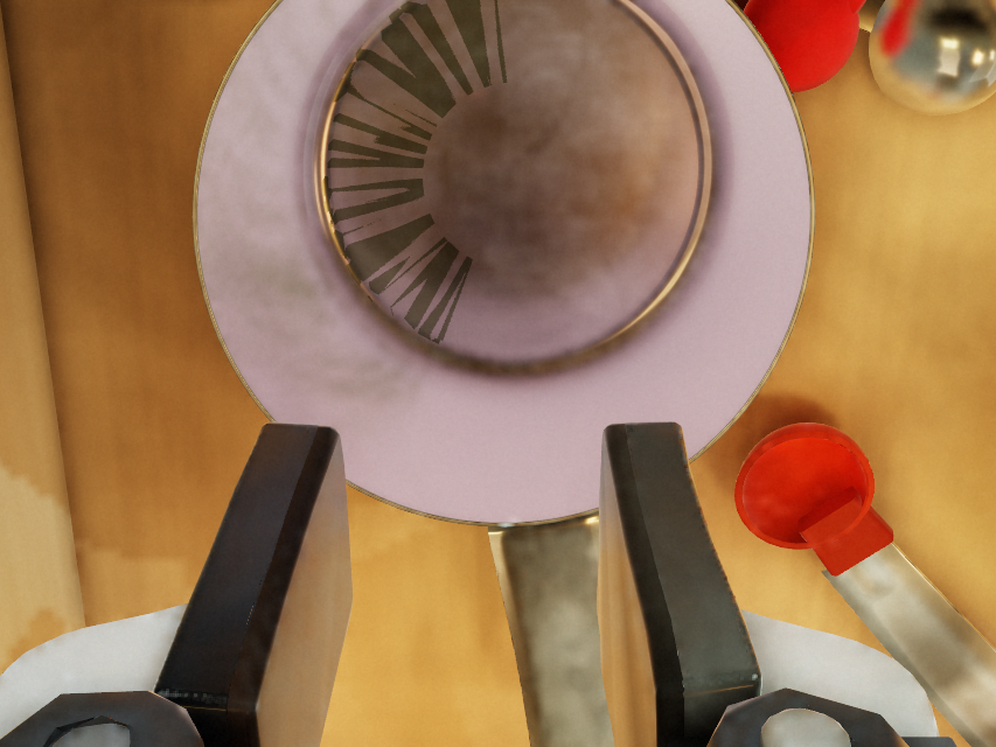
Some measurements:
how far left right up down to get on the red measuring spoon @ <991, 705>
Answer in a sentence.
The in-plane displacement between the gripper axis and the red measuring spoon @ <991, 705> amounts to 9.8 centimeters to the right and 10.0 centimeters down.
Give the horizontal offset in the image from the fingertips to the spot at pixel <951, 705>. Answer in a sentence.
The horizontal offset in the image from the tool tip to the spot at pixel <951, 705> is 9.0 centimeters to the right.
Relative to the gripper's current aim, how far over and up or down is the spot at pixel <248, 175>? Answer in a sentence.
Aligning the claw with the spot at pixel <248, 175> in the gripper's frame takes 3.6 centimeters to the left and 1.0 centimeters up.
quick one: wrist camera frame, up or down for the fingers to point at the spot at pixel <951, 705>
Answer in a sentence.
In the camera picture, the jaws need to travel toward the spot at pixel <951, 705> by going down.
how far forward must the claw go to be level with the red measuring spoon @ <991, 705>
Answer in a sentence.
Along the gripper's pointing direction, the red measuring spoon @ <991, 705> lies ahead of the fingertips by 8.4 centimeters.
Quick check: fingertips to the spot at pixel <951, 705>, along the approach axis, how far? Answer in a sentence.
Along the gripper's pointing direction, the spot at pixel <951, 705> lies ahead of the fingertips by 8.4 centimeters.
How much distance separates the camera from the spot at pixel <248, 175>? Answer in a sentence.
Relative to the camera, the spot at pixel <248, 175> sits at a depth of 17.4 centimeters.
